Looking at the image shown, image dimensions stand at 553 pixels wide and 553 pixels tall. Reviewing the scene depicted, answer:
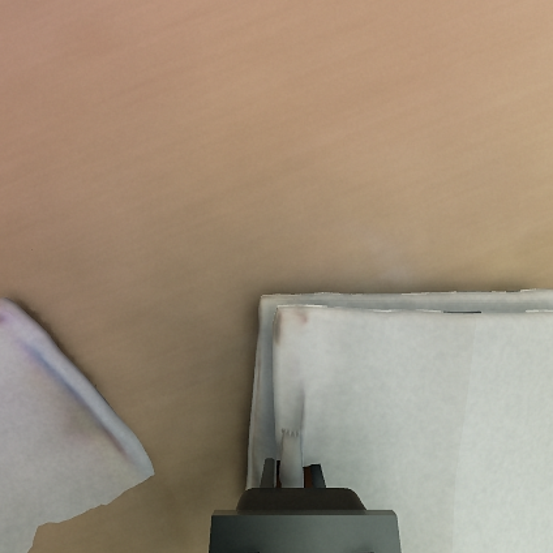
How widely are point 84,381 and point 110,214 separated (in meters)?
0.095

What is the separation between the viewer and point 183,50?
0.515 ft

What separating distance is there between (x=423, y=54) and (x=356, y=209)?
93mm

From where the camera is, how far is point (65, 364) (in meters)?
0.167

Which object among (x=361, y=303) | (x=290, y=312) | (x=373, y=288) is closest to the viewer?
(x=290, y=312)

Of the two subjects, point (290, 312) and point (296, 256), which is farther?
point (296, 256)

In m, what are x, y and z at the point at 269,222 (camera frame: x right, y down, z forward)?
(-0.004, -0.031, 0.164)

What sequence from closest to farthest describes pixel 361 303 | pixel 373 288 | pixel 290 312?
pixel 290 312, pixel 361 303, pixel 373 288

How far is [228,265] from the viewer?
0.167m

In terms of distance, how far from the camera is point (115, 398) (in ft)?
0.581

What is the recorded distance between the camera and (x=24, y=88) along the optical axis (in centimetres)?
16.3

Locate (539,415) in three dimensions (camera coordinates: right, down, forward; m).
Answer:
(0.117, 0.061, 0.130)

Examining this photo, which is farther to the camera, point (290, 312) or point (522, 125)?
point (522, 125)

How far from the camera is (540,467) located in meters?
0.137

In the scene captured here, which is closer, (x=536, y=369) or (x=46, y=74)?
(x=536, y=369)

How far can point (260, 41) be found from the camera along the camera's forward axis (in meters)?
0.155

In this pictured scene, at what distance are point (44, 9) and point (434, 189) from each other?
0.241 m

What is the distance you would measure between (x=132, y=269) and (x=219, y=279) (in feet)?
0.166

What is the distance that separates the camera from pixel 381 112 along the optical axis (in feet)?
0.510

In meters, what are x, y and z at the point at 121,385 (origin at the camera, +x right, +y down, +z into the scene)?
(-0.089, 0.062, 0.176)

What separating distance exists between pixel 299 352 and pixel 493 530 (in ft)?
0.398

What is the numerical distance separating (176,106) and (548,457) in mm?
257

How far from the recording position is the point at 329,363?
0.390 feet
